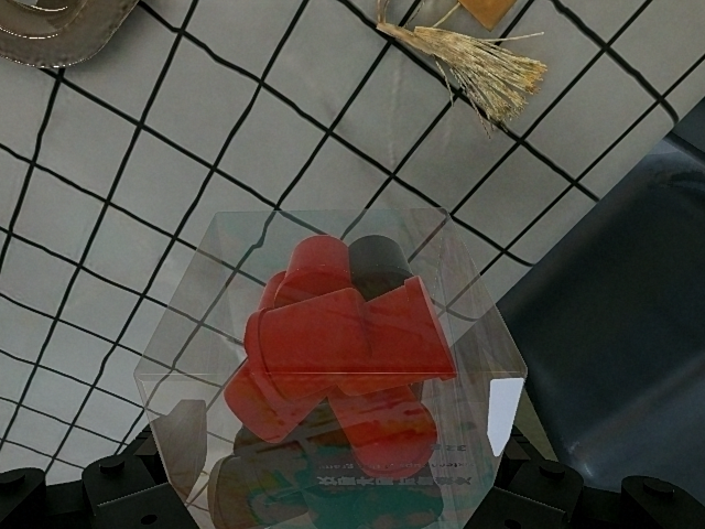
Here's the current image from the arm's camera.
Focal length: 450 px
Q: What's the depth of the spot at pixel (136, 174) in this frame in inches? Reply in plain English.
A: The depth of the spot at pixel (136, 174) is 8.6 inches.
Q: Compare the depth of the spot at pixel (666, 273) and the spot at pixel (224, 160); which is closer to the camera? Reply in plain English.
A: Of the spot at pixel (666, 273) and the spot at pixel (224, 160), the one in front from the camera's view is the spot at pixel (224, 160).
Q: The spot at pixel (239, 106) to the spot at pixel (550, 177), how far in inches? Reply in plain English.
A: The spot at pixel (550, 177) lies at a distance from the spot at pixel (239, 106) of about 6.0 inches.
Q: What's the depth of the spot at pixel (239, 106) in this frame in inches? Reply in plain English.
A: Looking through the camera, the spot at pixel (239, 106) is about 8.0 inches away.
